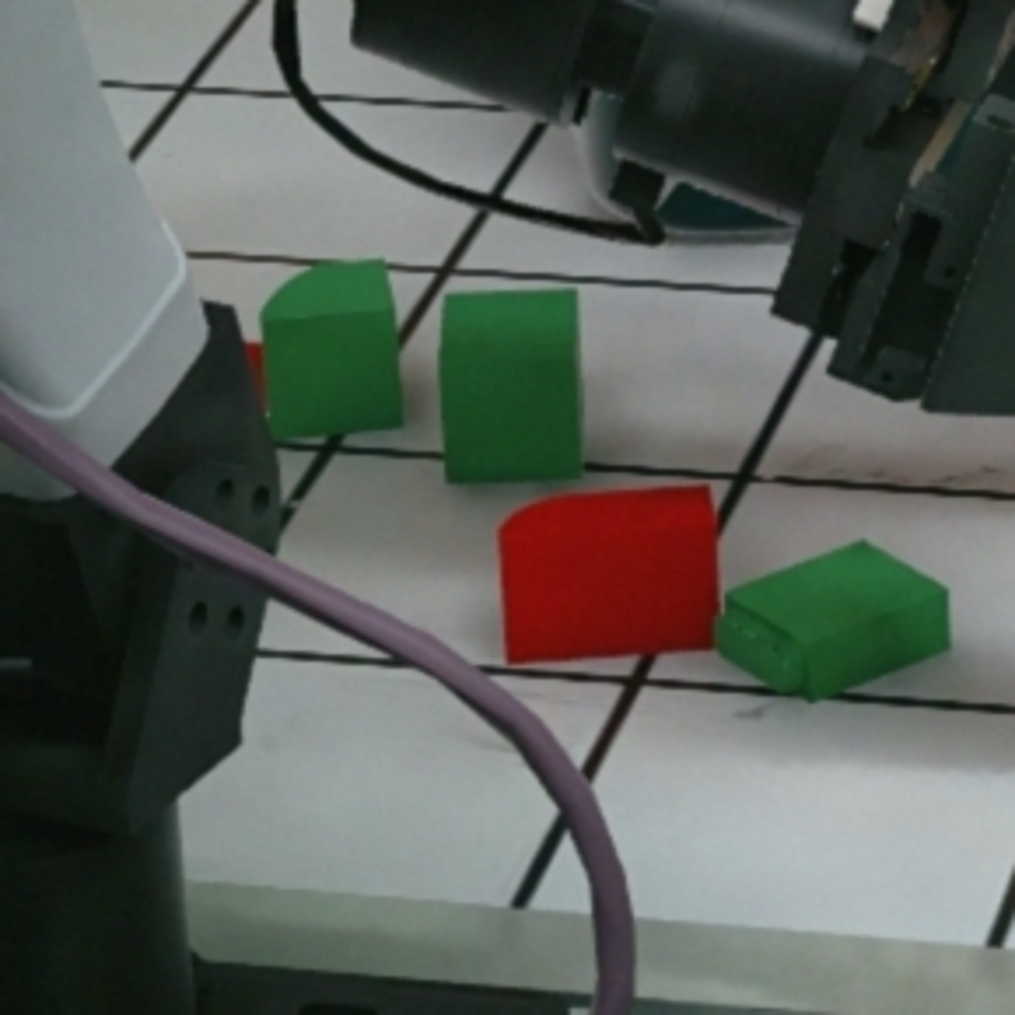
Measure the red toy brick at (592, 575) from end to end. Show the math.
Real size: about 4.7 cm
Opposite edges: (501, 582), (716, 566)
Size in pixels = sqrt((716 - 501)^2 + (582 - 566)^2) = 216 px
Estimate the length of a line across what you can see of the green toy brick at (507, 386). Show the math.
Real size: about 3.3 cm
Opposite edges: (441, 389), (583, 383)
Size in pixels = sqrt((583 - 441)^2 + (389 - 383)^2) = 142 px
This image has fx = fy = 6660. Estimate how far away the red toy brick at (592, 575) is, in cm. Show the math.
Depth = focal length * real size / size in pixels = 6660 * 4.7 / 216 = 144.9 cm
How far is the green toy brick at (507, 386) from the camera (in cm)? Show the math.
Depth = focal length * real size / size in pixels = 6660 * 3.3 / 142 = 154.8 cm
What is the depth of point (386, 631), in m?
1.18
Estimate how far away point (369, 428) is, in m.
1.57
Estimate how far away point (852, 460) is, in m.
1.55
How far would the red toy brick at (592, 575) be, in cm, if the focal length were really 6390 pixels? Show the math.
Depth = focal length * real size / size in pixels = 6390 * 4.7 / 216 = 139.0 cm
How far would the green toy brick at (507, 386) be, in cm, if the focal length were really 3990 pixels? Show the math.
Depth = focal length * real size / size in pixels = 3990 * 3.3 / 142 = 92.7 cm
